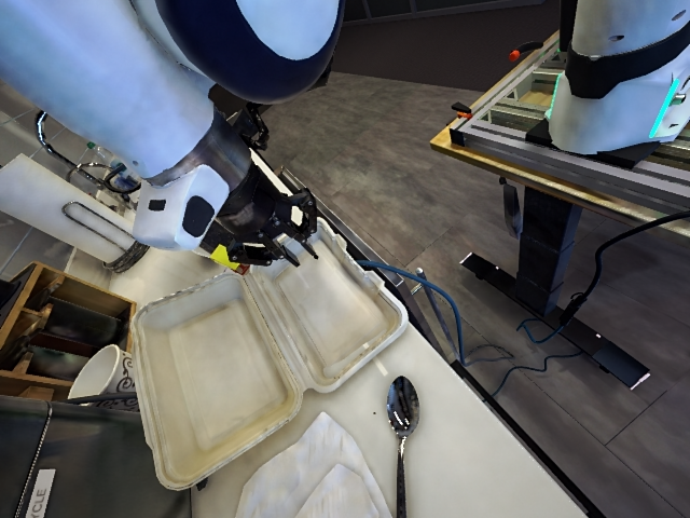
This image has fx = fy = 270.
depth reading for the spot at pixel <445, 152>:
26 inches
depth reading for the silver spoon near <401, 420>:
11 inches
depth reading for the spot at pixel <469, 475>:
9 inches
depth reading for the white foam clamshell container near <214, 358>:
14 inches
